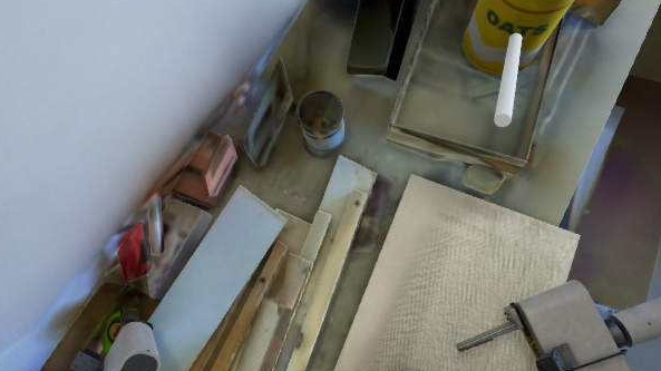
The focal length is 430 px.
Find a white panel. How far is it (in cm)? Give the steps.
Pixel: (248, 221)
Opposite edges: (164, 296), (215, 329)
Size in pixels = √((215 − 164)² + (329 − 296)²) = 61 px
True size ≈ 9.4 cm
Distance = focal length × true size / size in pixels = 430 × 9.4 / 61 = 66.3 cm
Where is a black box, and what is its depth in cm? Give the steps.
Pixel: (386, 7)
Opposite edges: (360, 0), (402, 9)
Size in pixels = √((402 − 360)² + (9 − 0)²) = 43 px
True size ≈ 8.0 cm
Distance = focal length × true size / size in pixels = 430 × 8.0 / 43 = 80.0 cm
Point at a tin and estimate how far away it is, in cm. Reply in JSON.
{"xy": [327, 127], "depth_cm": 69.0}
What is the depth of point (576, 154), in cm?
71.4
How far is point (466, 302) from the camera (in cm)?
66.1
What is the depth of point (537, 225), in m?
0.68
